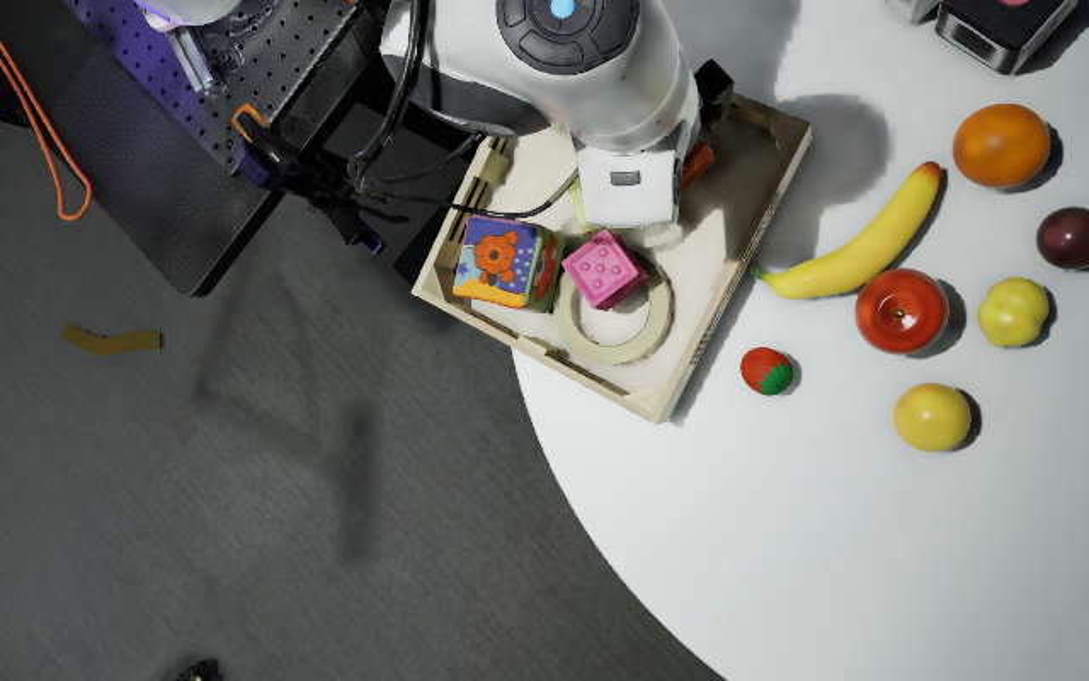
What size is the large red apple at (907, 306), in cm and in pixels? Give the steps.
Actual span ≈ 7.2 cm
Edges: (862, 337), (939, 286)
Span in the image = √((939 − 862)² + (337 − 286)²) = 92 px
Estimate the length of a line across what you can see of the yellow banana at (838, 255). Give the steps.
Actual span ≈ 15.2 cm
Edges: (776, 294), (933, 198)
Span in the image = √((933 − 776)² + (294 − 198)²) = 184 px
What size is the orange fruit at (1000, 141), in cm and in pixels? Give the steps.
Actual span ≈ 6.7 cm
Edges: (1000, 104), (1000, 188)
Span in the image = 188 − 104 = 84 px
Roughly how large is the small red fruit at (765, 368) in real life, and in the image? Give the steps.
Actual span ≈ 4.9 cm
Edges: (747, 350), (786, 389)
Span in the image = √((786 − 747)² + (389 − 350)²) = 55 px
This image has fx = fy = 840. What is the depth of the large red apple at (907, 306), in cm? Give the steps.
Distance from the camera = focal length × actual span / span in the image = 840 × 7.2 / 92 = 65.7 cm
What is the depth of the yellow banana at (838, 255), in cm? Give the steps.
Distance from the camera = focal length × actual span / span in the image = 840 × 15.2 / 184 = 69.4 cm
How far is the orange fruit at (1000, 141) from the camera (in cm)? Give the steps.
Distance from the camera = focal length × actual span / span in the image = 840 × 6.7 / 84 = 67.0 cm
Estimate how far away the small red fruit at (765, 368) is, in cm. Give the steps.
Distance from the camera = focal length × actual span / span in the image = 840 × 4.9 / 55 = 74.8 cm
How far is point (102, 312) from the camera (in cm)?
198.7
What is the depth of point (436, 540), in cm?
168.7
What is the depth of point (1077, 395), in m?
0.704
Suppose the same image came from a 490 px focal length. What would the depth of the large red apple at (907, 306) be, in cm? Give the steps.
Distance from the camera = focal length × actual span / span in the image = 490 × 7.2 / 92 = 38.3 cm
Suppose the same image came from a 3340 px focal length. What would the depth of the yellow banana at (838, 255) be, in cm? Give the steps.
Distance from the camera = focal length × actual span / span in the image = 3340 × 15.2 / 184 = 275.9 cm
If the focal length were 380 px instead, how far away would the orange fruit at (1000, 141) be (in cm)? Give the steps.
Distance from the camera = focal length × actual span / span in the image = 380 × 6.7 / 84 = 30.3 cm
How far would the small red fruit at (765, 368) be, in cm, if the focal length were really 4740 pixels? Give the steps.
Distance from the camera = focal length × actual span / span in the image = 4740 × 4.9 / 55 = 422.3 cm
